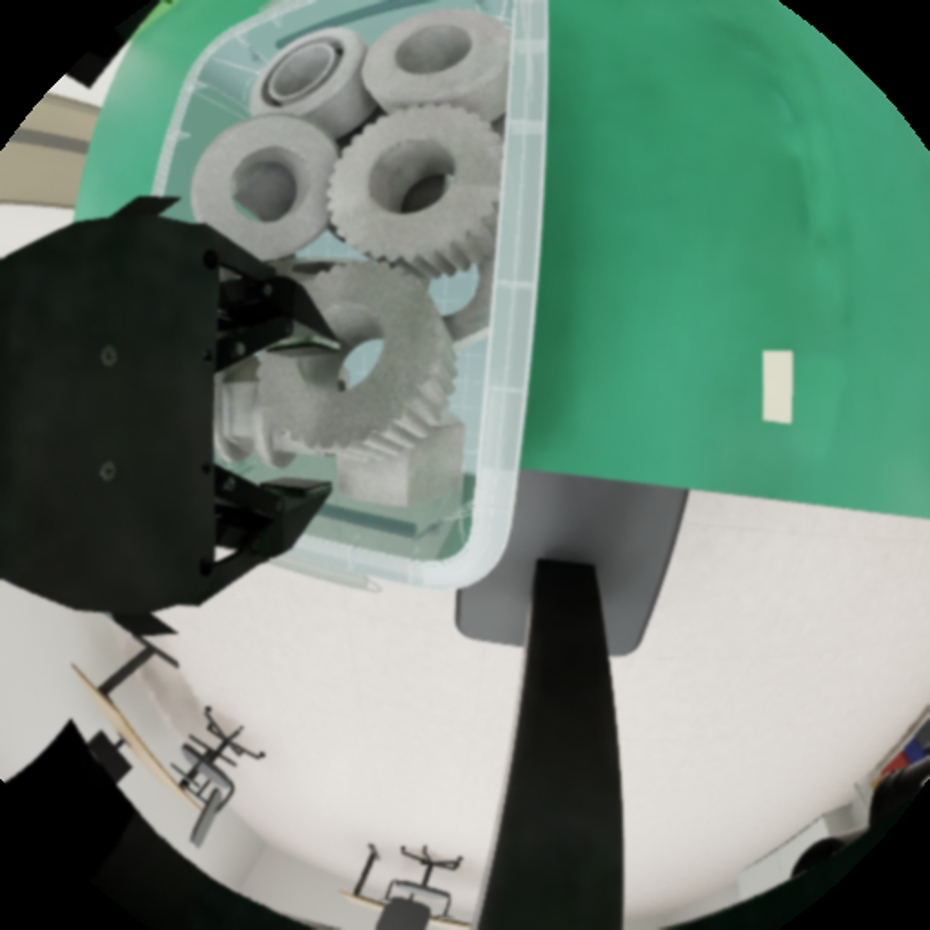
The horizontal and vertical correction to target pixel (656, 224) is eight inches right and six inches up.
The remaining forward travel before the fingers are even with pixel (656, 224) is five inches.
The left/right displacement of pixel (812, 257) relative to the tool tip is fourteen inches right.
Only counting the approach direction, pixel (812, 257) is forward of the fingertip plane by four inches.
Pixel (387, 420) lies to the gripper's right.
